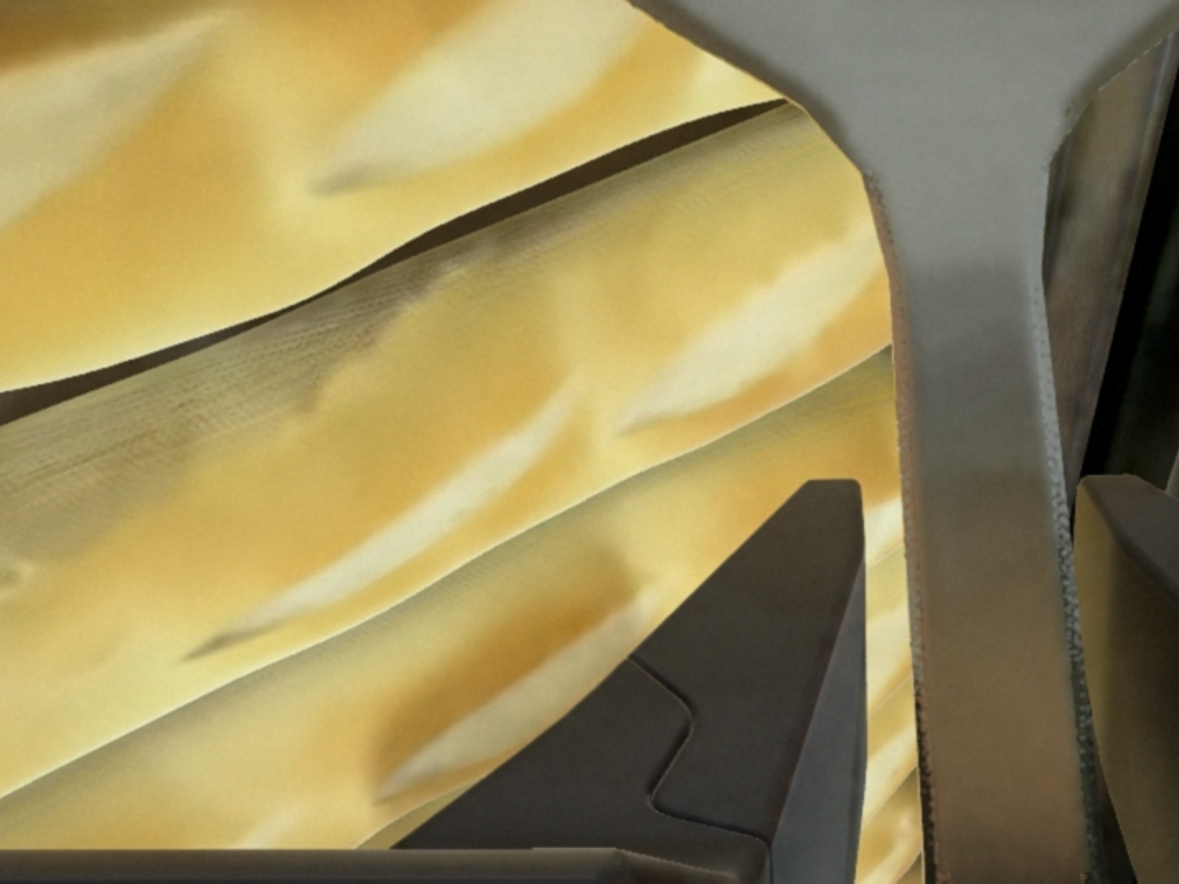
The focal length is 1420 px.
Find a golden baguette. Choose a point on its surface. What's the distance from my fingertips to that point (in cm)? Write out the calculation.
Where the fingertips would meet: pixel (946, 542), depth ≈ 10.9 cm
Golden baguette: pixel (253, 550), depth ≈ 27.3 cm
Ahead = object depth − fingertip depth = 27.3 − 10.9 = 16.4 cm
Right of the fingertips ≈ -11.0 cm
Down from the fingertips ≈ 1.7 cm
Straight-line distance = √(ahead² + right² + down²) = √(16.4² + (-11.0)² + 1.7²) = 19.8 cm
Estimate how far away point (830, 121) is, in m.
0.11
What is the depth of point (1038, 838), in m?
0.09
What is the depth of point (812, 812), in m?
0.07
